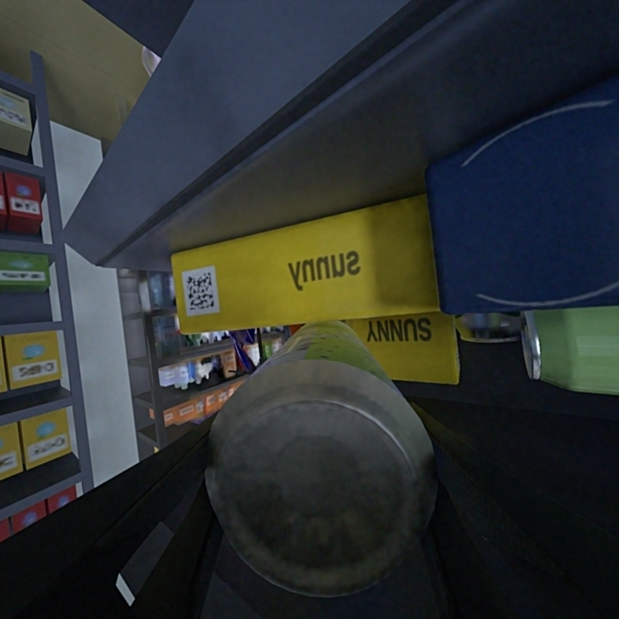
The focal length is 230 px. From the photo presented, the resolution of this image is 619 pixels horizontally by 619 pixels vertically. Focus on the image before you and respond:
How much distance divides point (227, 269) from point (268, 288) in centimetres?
3.7

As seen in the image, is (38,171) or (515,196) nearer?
(515,196)

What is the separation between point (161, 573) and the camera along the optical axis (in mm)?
63

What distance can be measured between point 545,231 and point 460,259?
2.5 cm

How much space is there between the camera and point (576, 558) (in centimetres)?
3.5

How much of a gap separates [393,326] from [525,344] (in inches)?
5.71

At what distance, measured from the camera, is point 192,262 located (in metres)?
0.183

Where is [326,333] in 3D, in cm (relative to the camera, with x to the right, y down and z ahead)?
(0.8, 1.2, 11.2)

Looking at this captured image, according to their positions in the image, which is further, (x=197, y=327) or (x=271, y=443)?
(x=197, y=327)

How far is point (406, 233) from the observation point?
0.134m

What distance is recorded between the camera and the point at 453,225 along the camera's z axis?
0.315ft

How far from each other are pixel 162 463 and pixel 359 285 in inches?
4.81

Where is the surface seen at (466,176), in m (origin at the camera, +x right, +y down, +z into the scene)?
(0.062, -0.053, 0.092)

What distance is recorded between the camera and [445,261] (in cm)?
9.9

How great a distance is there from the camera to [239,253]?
16.9 cm

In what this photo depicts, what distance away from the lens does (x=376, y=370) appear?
7.1cm

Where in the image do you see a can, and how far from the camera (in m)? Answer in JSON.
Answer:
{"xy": [330, 473], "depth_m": 0.065}

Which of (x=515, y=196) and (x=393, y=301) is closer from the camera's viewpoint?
(x=515, y=196)
